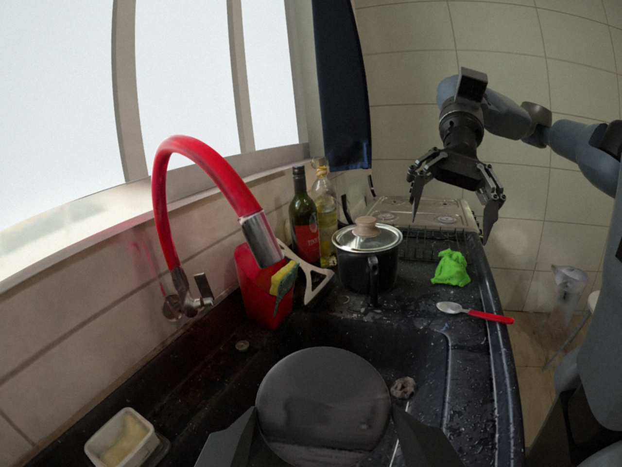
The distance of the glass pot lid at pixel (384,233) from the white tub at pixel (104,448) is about 27.7 inches.
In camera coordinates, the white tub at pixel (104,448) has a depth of 9.2 inches.
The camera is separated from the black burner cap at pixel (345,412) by 4.5 inches.
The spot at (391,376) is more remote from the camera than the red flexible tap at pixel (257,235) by 11.3 inches.
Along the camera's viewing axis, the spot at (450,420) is 11.7 inches out.
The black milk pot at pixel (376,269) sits 21.9 inches from the camera.
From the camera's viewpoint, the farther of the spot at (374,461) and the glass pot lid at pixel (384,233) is the glass pot lid at pixel (384,233).
